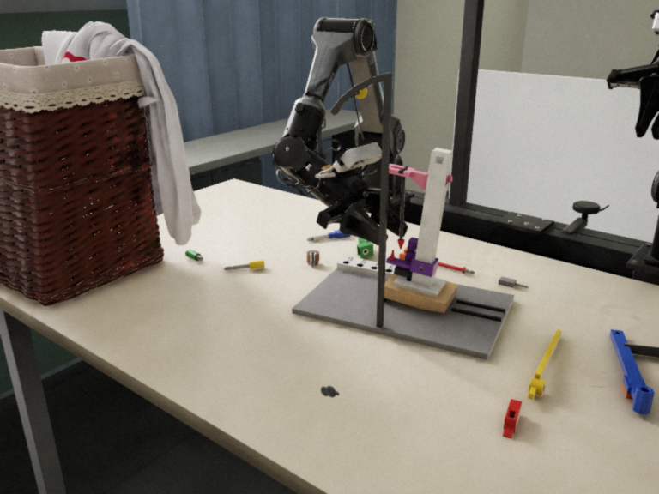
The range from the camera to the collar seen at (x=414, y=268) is 92.5 centimetres.
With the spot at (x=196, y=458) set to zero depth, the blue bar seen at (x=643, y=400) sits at -101.0 centimetres.
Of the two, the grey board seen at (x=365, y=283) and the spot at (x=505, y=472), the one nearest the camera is the spot at (x=505, y=472).
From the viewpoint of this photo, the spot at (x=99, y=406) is 192.5 centimetres away.
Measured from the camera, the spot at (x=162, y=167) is 101.1 centimetres away.
